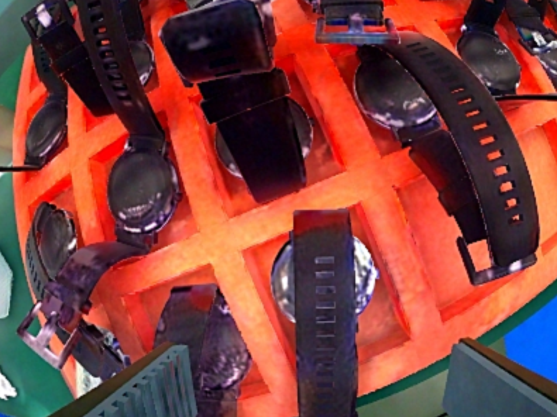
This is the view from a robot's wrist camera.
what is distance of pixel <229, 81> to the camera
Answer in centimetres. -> 6.8 cm
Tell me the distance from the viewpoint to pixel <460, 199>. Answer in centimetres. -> 8.4 cm
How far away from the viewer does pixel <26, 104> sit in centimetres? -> 14.6 cm
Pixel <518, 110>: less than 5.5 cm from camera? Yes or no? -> no
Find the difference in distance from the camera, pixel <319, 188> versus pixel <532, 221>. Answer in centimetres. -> 5.4 cm
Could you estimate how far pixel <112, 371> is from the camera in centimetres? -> 8.6 cm
